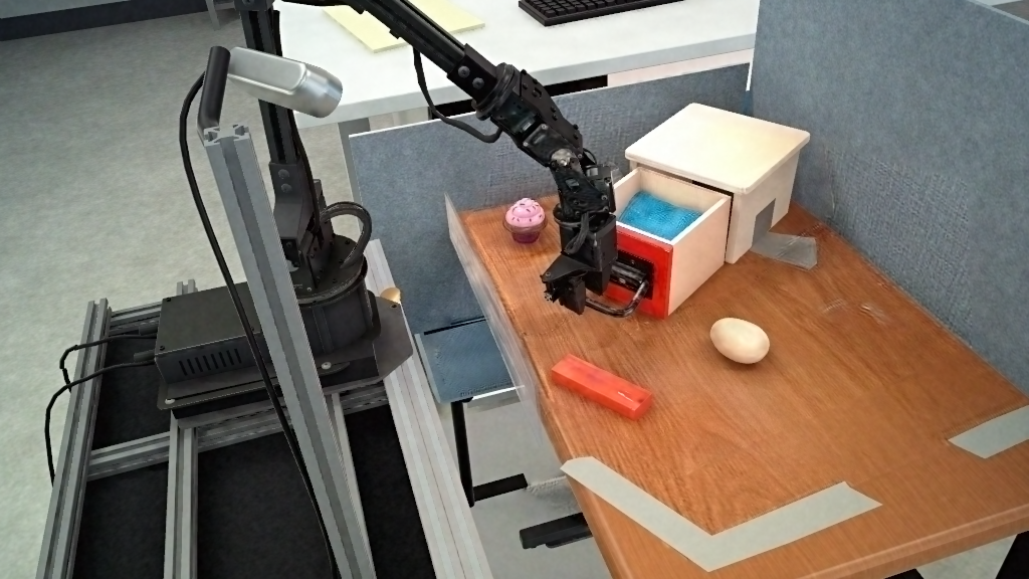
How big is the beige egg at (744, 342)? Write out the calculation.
Actual size ≈ 5.5 cm
Endpoints: (712, 326), (766, 353)
Apparent size = √((766 - 712)² + (353 - 326)²) = 60 px
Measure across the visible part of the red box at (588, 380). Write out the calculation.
Actual size ≈ 9.4 cm
Endpoints: (556, 364), (646, 409)
Apparent size = √((646 - 556)² + (409 - 364)²) = 101 px
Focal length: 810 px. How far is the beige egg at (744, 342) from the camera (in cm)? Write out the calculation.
Depth = focal length × actual size / apparent size = 810 × 5.5 / 60 = 74.2 cm
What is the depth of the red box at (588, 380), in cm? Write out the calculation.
Depth = focal length × actual size / apparent size = 810 × 9.4 / 101 = 75.4 cm
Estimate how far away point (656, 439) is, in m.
0.69
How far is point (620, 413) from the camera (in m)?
0.72
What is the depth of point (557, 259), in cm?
73.9
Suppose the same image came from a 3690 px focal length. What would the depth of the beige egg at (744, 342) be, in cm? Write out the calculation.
Depth = focal length × actual size / apparent size = 3690 × 5.5 / 60 = 338.2 cm
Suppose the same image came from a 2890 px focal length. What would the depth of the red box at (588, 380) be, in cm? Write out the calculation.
Depth = focal length × actual size / apparent size = 2890 × 9.4 / 101 = 269.0 cm
